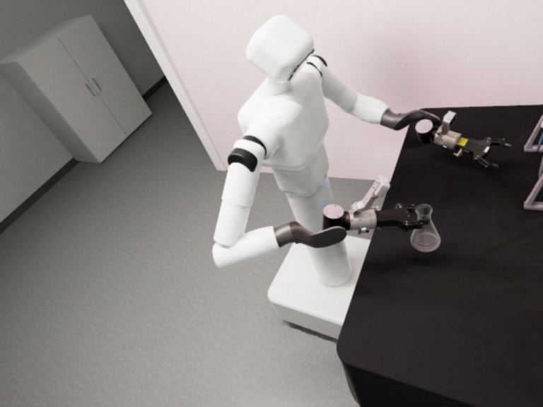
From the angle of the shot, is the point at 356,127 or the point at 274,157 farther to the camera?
the point at 356,127

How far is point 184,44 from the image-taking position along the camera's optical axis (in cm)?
238.0

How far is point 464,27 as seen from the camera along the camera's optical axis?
5.359ft

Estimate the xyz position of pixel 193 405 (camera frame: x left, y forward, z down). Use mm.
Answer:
(388, 1827, 1005)

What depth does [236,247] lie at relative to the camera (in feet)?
3.448

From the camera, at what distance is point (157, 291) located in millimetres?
2435

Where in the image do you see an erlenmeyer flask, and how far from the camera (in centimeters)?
[423,235], 107.9 centimeters

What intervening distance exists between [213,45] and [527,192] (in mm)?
1870

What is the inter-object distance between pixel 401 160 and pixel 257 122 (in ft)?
2.377

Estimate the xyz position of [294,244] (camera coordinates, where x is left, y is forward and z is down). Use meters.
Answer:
(-0.124, 1.984, 0.223)

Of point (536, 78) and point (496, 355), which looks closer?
point (496, 355)

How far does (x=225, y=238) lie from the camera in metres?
1.044

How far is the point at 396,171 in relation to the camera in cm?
146.3

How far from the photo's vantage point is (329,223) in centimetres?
103.3

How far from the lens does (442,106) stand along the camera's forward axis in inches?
76.26

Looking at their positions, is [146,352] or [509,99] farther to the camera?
[146,352]

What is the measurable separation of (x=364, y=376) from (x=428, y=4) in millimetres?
1554

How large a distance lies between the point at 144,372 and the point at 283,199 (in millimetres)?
1395
